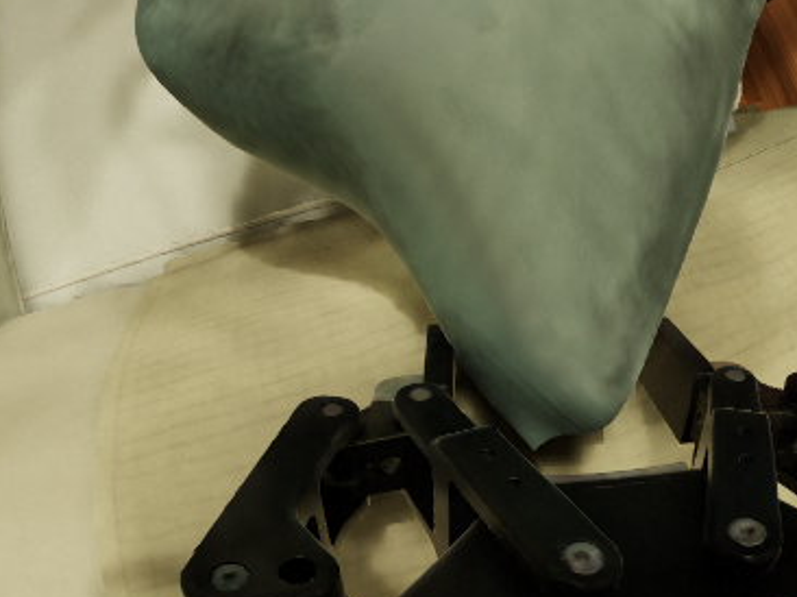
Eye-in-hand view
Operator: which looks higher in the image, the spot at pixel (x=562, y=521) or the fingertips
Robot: the fingertips
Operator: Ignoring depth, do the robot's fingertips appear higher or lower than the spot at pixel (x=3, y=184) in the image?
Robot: lower
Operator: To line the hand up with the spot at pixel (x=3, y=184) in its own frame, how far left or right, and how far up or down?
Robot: 33.8 cm left, 3.1 cm up
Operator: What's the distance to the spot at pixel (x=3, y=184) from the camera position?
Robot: 31.0 cm
